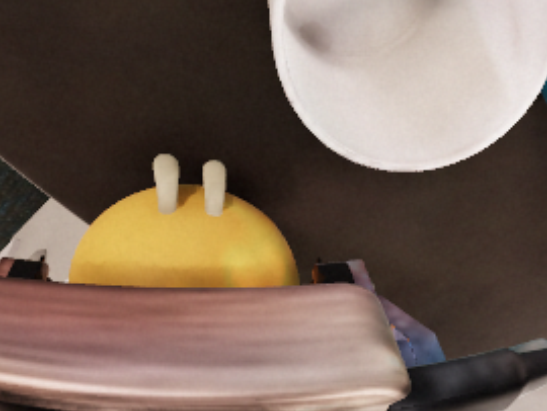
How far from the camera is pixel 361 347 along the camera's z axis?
0.071 metres

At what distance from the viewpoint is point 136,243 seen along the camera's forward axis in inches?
4.40

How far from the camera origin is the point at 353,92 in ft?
0.377

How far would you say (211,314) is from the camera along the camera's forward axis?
75mm

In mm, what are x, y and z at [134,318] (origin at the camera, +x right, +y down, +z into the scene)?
(-22, 19, 72)

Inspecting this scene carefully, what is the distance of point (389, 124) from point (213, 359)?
0.221ft

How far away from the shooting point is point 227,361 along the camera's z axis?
0.220ft

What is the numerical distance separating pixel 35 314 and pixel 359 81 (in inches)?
3.81

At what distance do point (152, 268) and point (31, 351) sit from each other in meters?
0.048

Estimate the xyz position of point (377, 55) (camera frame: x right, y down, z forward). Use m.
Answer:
(0.032, -0.043, 0.129)

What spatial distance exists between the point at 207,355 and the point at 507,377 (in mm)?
52

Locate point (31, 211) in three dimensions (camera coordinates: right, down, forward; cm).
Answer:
(-48.3, 2.8, 83.9)

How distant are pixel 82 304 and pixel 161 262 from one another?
3.7cm

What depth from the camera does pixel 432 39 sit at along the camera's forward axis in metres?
0.120

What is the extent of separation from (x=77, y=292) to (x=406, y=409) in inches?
2.29

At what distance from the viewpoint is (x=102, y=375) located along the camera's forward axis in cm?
6.2

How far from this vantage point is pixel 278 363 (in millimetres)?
67

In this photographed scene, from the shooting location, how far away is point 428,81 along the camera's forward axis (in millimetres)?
114
